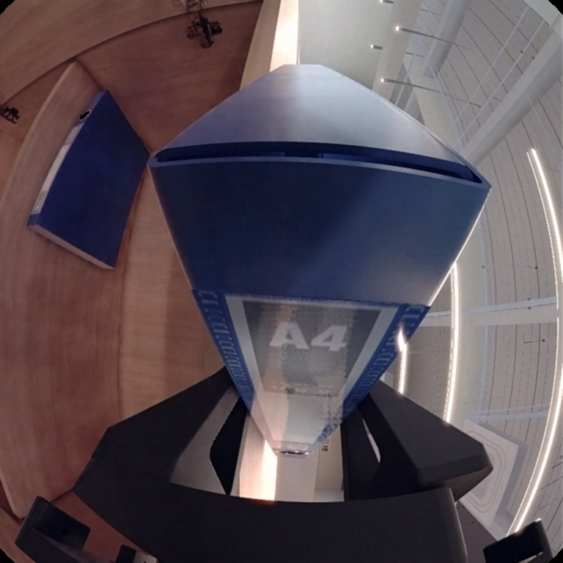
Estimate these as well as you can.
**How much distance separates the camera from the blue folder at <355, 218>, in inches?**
1.0 inches

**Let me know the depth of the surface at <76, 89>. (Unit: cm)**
31.8 centimeters

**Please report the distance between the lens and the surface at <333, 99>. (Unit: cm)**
4.0 centimeters

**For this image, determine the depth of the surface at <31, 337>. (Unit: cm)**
30.6 centimeters

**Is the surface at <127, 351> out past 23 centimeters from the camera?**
yes

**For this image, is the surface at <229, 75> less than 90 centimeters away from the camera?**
yes

